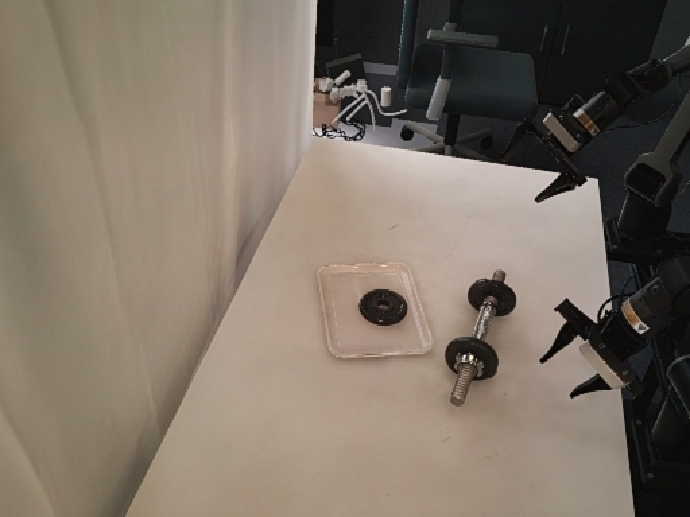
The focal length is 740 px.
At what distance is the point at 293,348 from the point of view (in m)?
1.360

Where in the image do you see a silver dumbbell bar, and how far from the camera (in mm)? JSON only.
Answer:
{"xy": [484, 325], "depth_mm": 1346}

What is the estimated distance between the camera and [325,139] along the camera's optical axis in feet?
6.423

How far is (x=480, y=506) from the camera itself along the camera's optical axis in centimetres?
112.1

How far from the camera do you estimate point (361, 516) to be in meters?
1.099

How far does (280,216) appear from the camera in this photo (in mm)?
1679

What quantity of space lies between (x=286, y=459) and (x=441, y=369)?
1.099 feet

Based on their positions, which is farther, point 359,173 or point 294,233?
point 359,173

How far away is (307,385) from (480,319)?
0.338m

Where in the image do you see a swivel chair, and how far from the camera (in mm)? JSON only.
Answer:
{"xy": [437, 63], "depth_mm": 2967}

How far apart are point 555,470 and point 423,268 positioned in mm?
522

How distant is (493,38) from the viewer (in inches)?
101.55

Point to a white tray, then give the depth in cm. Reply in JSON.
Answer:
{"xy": [342, 300], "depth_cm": 146.0}

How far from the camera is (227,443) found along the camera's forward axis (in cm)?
118.8

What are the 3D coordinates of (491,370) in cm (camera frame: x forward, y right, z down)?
(128.1, 25.2, 19.4)

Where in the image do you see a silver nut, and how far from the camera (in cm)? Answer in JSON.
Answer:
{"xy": [477, 369], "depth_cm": 126.6}

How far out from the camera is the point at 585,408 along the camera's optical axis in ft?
4.206

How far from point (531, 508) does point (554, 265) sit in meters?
0.611

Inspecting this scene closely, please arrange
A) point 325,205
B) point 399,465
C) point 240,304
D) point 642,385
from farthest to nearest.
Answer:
1. point 325,205
2. point 240,304
3. point 399,465
4. point 642,385

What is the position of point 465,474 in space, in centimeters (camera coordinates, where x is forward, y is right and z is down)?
(116.5, 18.9, 33.9)

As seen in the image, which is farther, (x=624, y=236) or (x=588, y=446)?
(x=624, y=236)

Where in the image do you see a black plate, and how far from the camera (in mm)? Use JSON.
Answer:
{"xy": [480, 348], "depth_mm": 1260}
